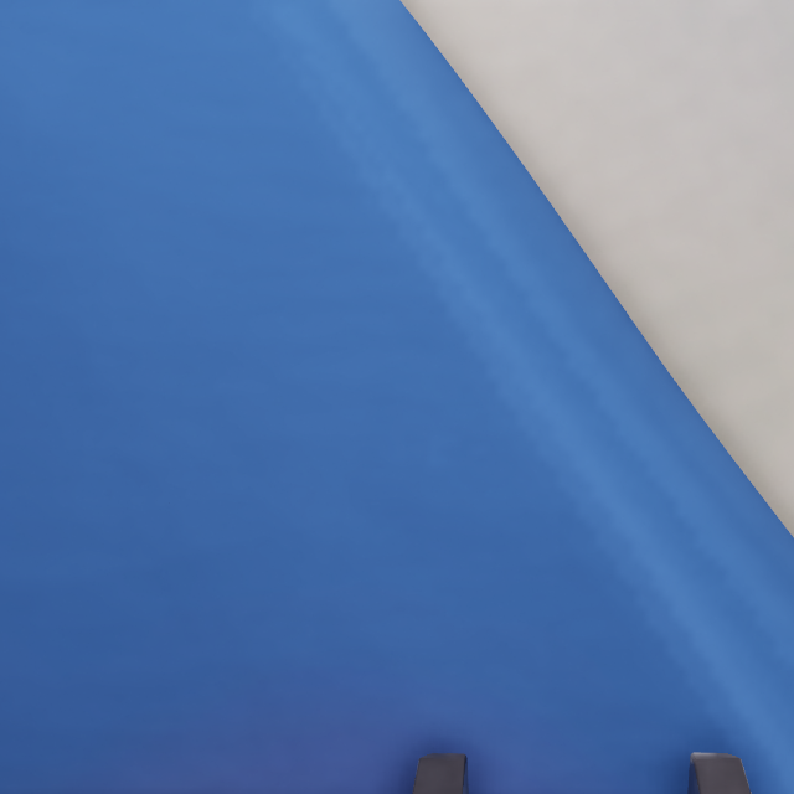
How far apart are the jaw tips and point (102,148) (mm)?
About 152 mm.
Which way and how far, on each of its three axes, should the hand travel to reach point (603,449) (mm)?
Right 5 mm, then up 46 mm, then forward 44 mm.
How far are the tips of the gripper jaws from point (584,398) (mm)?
About 74 mm.
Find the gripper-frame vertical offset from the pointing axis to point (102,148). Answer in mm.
Up 102 mm.
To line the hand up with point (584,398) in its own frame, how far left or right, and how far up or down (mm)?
Right 2 mm, then up 54 mm.
